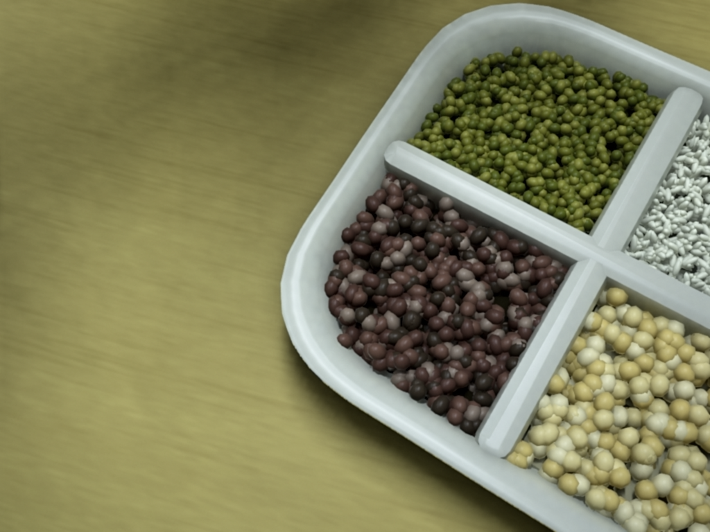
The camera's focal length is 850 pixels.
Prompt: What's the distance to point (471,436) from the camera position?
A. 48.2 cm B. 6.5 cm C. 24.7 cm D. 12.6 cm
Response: C

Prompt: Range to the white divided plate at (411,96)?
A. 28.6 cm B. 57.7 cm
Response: A

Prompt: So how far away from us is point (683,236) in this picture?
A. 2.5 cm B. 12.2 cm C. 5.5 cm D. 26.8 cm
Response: D

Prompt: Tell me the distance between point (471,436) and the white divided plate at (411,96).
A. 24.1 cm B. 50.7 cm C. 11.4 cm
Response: C

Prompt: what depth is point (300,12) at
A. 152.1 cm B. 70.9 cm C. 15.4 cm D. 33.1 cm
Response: D

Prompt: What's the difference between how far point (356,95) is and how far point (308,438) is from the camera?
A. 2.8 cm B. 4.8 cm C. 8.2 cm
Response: B

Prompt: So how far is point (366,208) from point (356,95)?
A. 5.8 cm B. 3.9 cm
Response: A

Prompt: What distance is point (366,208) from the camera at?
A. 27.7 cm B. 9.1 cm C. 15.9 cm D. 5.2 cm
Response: A

